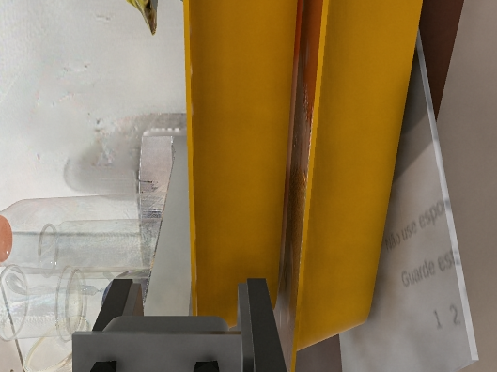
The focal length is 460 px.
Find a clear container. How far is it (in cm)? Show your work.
Position in the image: (33, 297)
Opposite edges: (23, 339), (28, 266)
Span in the image = sqrt((28 - 23)^2 + (339 - 266)^2) = 73 px
Actual span ≈ 6.7 cm
Depth = focal length * actual span / span in the image = 460 * 6.7 / 73 = 42.2 cm
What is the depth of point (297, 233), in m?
0.16
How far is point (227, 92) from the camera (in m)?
0.15
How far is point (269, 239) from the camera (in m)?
0.18
